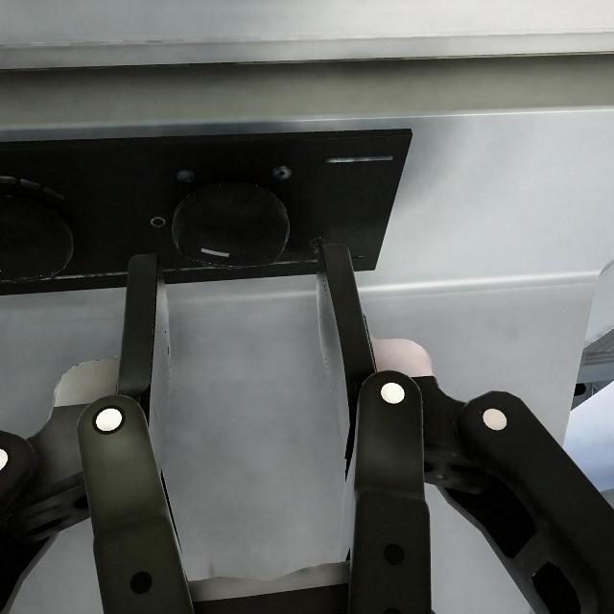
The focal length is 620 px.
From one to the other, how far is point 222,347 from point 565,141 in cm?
10.6

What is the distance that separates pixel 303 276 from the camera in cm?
17.9

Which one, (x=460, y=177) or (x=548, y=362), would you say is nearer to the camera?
(x=460, y=177)

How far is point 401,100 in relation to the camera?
0.439ft

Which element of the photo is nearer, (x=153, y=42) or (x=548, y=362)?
(x=153, y=42)

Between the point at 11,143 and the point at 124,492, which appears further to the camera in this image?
the point at 11,143

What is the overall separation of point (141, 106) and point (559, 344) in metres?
0.14

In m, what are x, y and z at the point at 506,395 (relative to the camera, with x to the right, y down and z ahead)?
(0.038, 0.017, 0.117)

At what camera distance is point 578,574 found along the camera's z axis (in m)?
0.10

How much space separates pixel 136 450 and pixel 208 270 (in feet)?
0.23

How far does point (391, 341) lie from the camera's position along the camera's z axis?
5.12 inches

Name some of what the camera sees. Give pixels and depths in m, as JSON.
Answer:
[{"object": "black panel", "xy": [250, 212], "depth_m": 0.138}]

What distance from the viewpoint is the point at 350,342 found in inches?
4.95

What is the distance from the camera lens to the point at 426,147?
0.464 feet

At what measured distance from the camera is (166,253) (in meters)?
0.16

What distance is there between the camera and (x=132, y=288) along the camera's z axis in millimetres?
132

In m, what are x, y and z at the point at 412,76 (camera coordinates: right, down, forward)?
(0.023, -0.051, 0.137)

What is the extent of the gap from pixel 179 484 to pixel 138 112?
10.4cm
